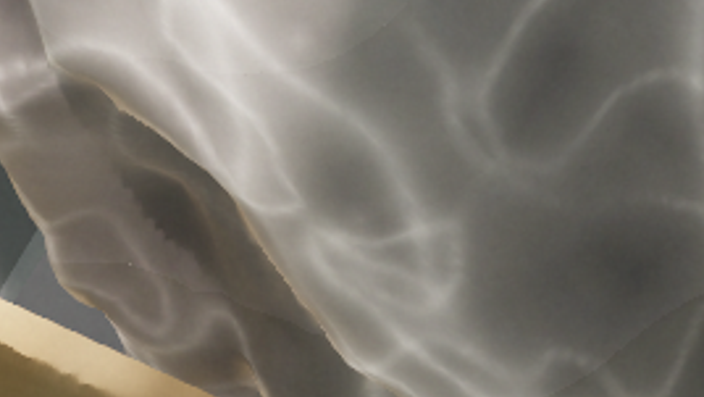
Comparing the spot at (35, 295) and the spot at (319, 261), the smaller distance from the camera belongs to the spot at (319, 261).
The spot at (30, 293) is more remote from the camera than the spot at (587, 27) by 7.1 in.
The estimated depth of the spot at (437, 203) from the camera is 20.5 in.
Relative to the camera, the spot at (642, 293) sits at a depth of 21.4 in.
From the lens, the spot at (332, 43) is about 19.7 in away.
